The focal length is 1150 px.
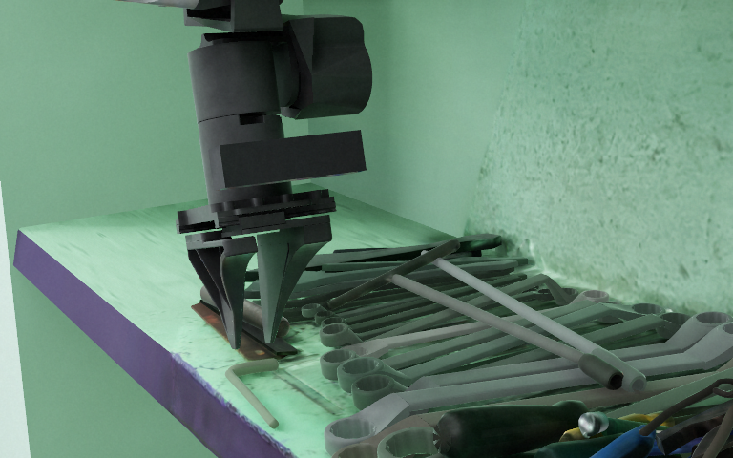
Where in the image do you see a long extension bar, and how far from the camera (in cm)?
[572, 337], 84.9 cm

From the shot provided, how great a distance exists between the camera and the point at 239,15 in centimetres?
72.4

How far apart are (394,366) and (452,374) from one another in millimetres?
80

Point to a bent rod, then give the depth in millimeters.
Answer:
(254, 365), 868 millimeters

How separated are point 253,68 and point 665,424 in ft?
1.128

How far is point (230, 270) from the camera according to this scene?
0.748 m

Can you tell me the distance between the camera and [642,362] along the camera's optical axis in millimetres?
837

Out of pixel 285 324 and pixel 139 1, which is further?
pixel 285 324

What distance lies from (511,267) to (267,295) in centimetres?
33.8

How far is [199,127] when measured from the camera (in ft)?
2.503

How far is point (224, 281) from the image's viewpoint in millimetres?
758

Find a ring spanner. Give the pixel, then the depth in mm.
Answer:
(335,334), 883 mm

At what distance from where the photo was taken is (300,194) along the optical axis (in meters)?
0.752

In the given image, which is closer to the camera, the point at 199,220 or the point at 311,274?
the point at 199,220

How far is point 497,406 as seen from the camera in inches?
25.81

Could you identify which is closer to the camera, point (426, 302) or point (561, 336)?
point (561, 336)

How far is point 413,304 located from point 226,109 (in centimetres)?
31.3

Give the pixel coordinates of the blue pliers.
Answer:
[631,444]

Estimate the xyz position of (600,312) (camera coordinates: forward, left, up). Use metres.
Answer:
(0.914, -0.186, -0.066)

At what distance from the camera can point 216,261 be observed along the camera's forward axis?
79.0 centimetres

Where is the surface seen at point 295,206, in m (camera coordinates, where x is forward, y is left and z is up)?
(0.734, 0.045, 0.014)
